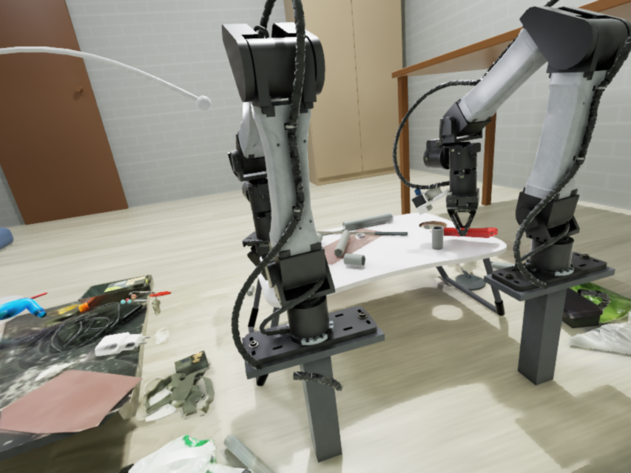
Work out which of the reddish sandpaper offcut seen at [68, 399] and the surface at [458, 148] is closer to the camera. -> the reddish sandpaper offcut seen at [68, 399]
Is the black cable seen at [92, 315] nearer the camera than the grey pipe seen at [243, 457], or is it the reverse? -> the grey pipe
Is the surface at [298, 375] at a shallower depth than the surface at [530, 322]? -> yep
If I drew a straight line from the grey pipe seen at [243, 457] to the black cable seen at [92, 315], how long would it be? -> around 0.402 m
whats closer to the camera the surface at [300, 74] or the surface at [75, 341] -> the surface at [300, 74]
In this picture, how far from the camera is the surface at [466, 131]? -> around 0.701 m
